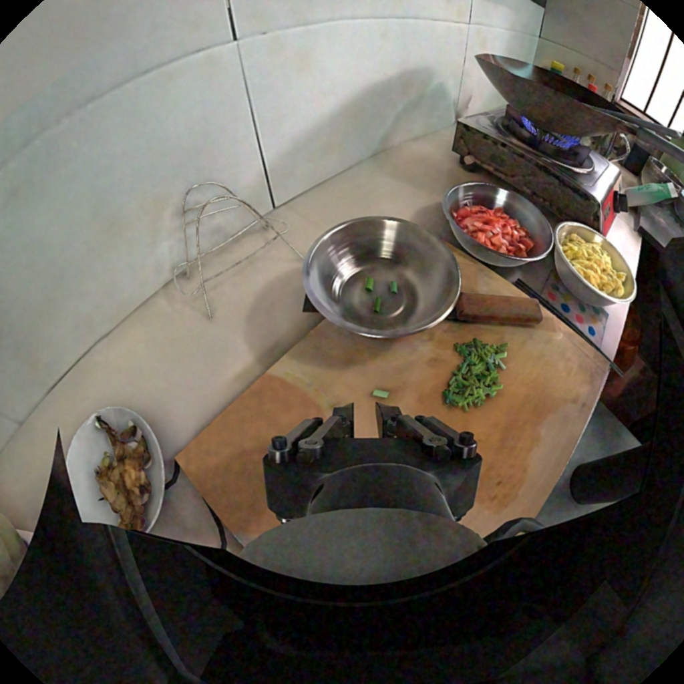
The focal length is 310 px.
depth from camera for the steel bowl at column 415, row 274
Give it in meters. Just the number.
Answer: 0.367
Estimate the depth separation of point column 412, row 157 relative to the wok at column 518, row 81. Give it in meters. Just the number.
Answer: 0.264
How far from the camera would you say the polka dot cloth at column 590, row 314 is, in meters? Just the number.
Answer: 0.372
depth from camera for point column 519, row 304
Give it in meters. Just the number.
Answer: 0.329
What depth would a depth sensor at the camera report for point column 492, row 539, in meters? Just the number.
Answer: 0.073
Point column 566, row 268 vs point column 528, row 525: is the first one nearer the camera? Yes or no?
Answer: no
Distance from camera: which is greater, point column 618, row 221 or point column 286, row 85?
Answer: point column 618, row 221
Say how far the wok at column 518, row 81 is from the steel bowl at column 415, row 274. Give it in meters. Just the number.
Answer: 0.379
